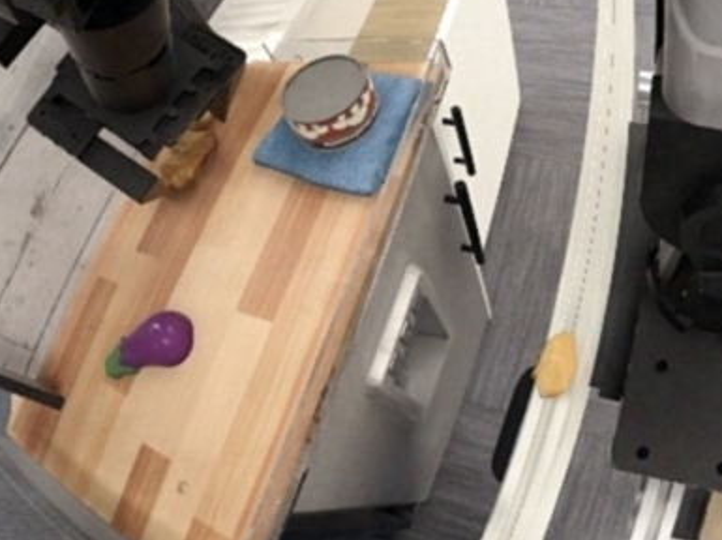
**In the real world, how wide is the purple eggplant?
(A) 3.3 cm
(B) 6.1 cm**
A

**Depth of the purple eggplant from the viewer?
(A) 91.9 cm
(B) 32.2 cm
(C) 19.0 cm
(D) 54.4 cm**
B

